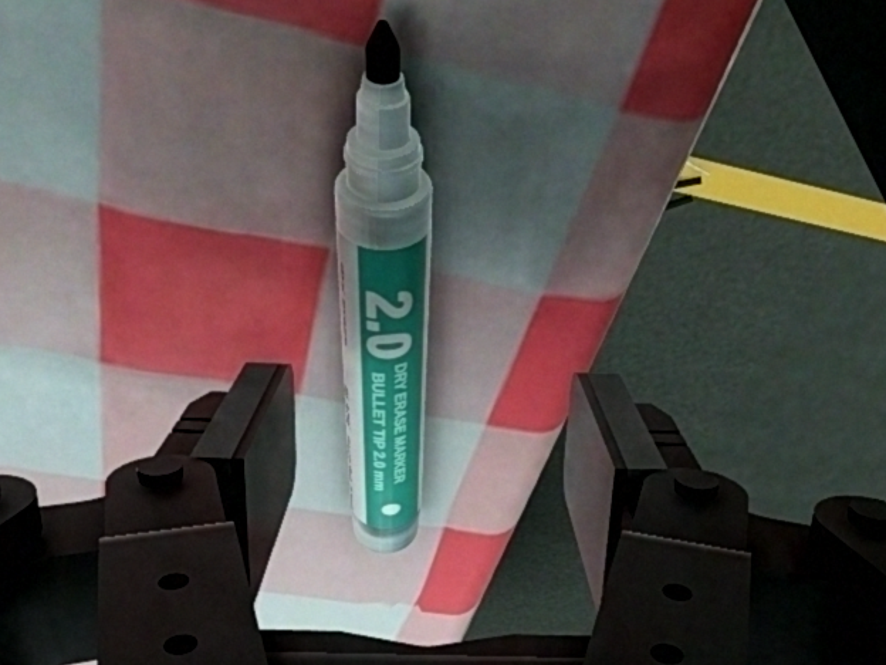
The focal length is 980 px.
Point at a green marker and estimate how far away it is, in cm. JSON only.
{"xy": [392, 267], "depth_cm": 16.4}
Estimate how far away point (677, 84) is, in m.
0.157
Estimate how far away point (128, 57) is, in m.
0.153
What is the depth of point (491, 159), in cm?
16.7
